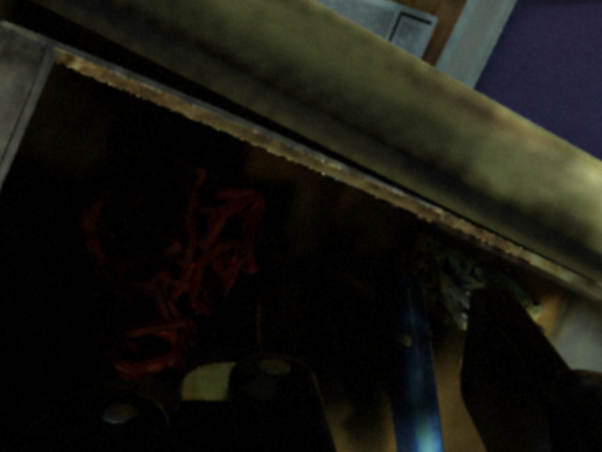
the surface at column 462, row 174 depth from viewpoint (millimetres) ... 135
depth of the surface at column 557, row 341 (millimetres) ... 216
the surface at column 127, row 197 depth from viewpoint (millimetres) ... 163
